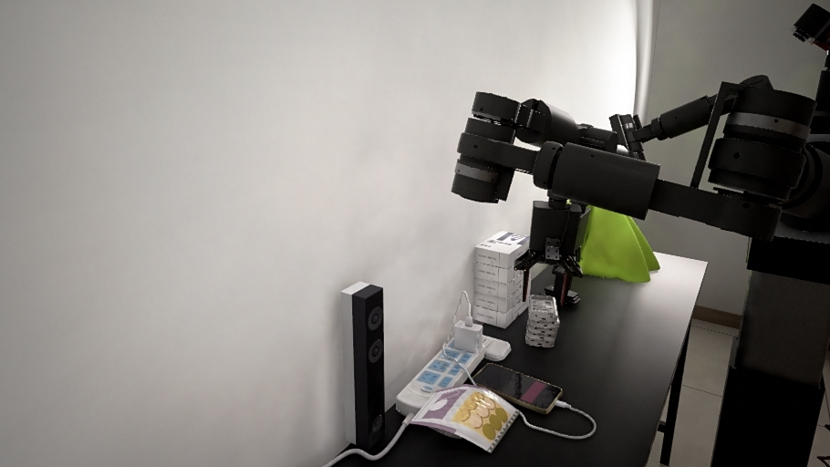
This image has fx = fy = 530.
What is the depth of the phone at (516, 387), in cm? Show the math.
Real size ≈ 16.1 cm
Endpoints: (477, 373), (555, 402)
Size in pixels = √((555 - 477)² + (402 - 373)²) = 83 px
Depth = focal length × real size / size in pixels = 530 × 16.1 / 83 = 102.8 cm
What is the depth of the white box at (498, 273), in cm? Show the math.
Real size ≈ 10.2 cm
Endpoints: (474, 271), (518, 275)
Size in pixels = √((518 - 474)² + (275 - 271)²) = 44 px
Depth = focal length × real size / size in pixels = 530 × 10.2 / 44 = 122.9 cm
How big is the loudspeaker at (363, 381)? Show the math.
Real size ≈ 26.9 cm
Endpoints: (362, 282), (364, 448)
Size in pixels = √((364 - 362)² + (448 - 282)²) = 166 px
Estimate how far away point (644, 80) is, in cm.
260.5
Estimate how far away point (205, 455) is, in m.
0.649
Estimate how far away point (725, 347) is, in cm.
262.8
